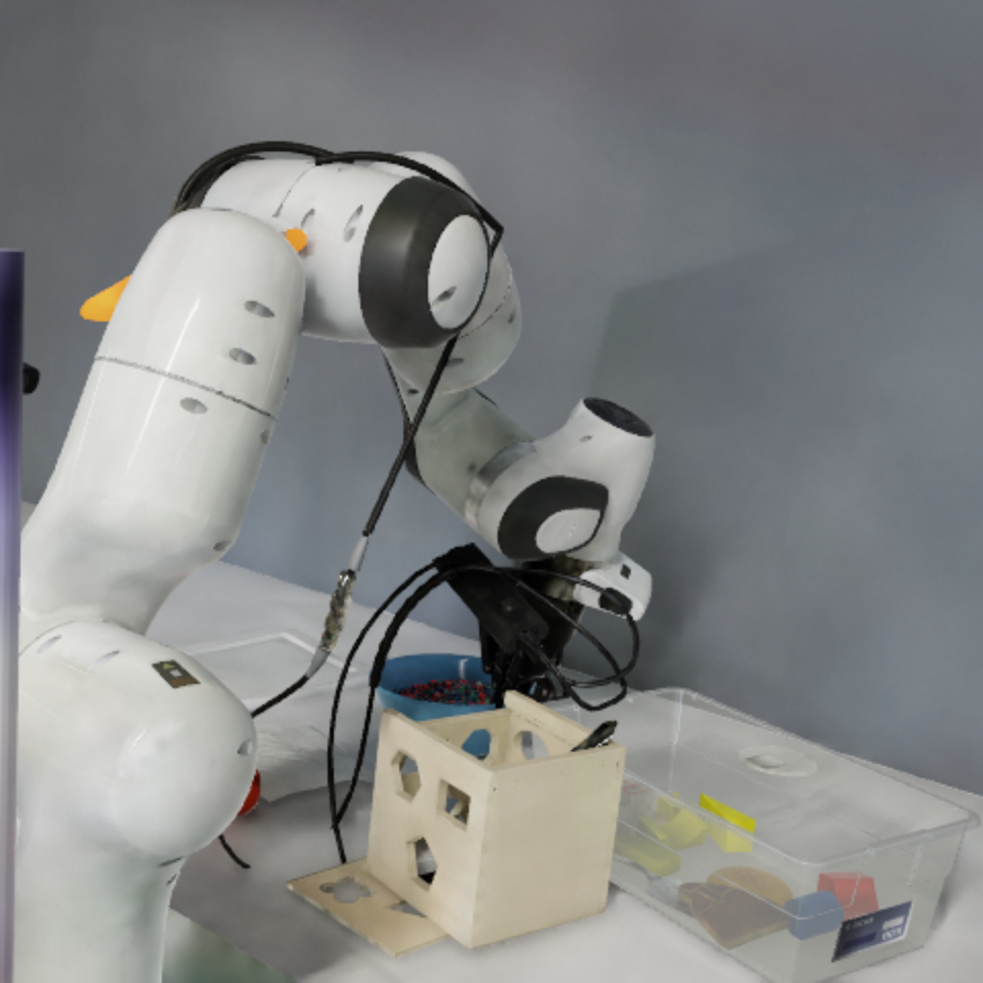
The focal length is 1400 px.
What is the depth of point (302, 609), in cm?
195.3
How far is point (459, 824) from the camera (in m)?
1.058
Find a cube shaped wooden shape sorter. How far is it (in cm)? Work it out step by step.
Position in the image: (545, 846)
Opposite edges: (373, 807), (616, 831)
Span in the image = √((616 − 373)² + (831 − 807)²) = 244 px
Real span ≈ 19.5 cm
Distance from the camera = focal length × real span ÷ span in the image = 1400 × 19.5 ÷ 244 = 111.9 cm
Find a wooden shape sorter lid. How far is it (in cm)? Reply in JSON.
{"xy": [414, 928], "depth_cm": 107.2}
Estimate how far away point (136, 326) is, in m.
0.769
